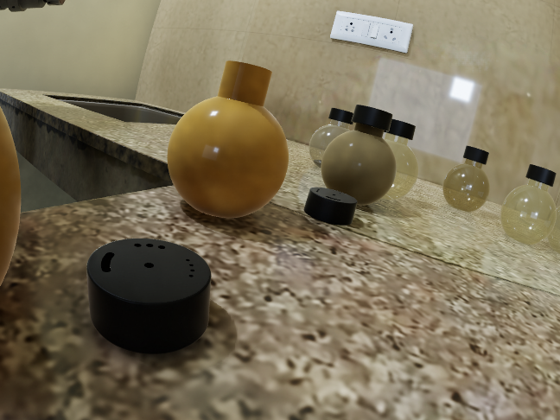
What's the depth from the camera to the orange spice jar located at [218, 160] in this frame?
164 mm

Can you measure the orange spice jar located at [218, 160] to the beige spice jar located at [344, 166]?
157 mm

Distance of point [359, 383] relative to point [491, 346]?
74 mm

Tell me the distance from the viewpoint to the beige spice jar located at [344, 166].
289 mm

